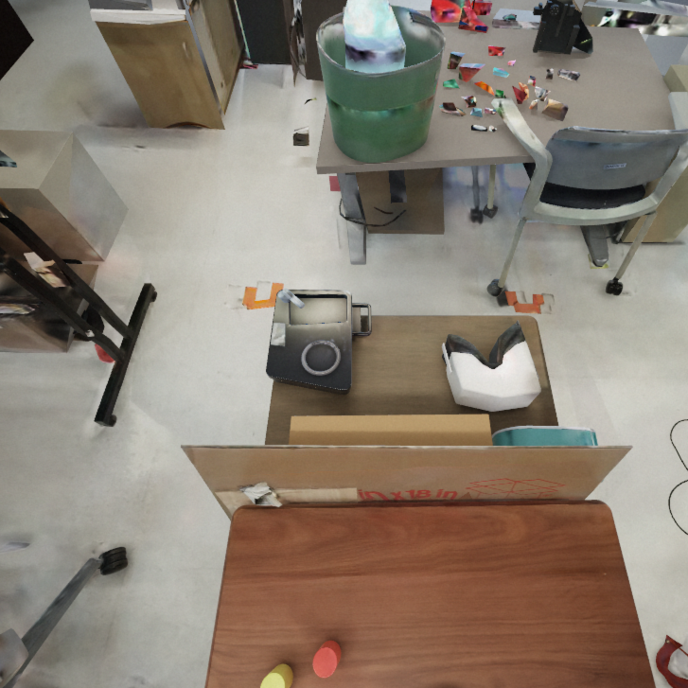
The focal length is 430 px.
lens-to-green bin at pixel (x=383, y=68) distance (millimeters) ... 1130
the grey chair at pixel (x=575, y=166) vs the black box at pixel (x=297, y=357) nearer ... black box
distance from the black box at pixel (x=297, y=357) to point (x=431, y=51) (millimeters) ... 982
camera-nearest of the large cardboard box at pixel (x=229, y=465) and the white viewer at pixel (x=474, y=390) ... large cardboard box
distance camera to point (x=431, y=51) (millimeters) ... 1180
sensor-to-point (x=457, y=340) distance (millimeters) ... 858
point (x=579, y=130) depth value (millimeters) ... 999
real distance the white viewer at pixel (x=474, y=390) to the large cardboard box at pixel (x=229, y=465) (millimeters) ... 452
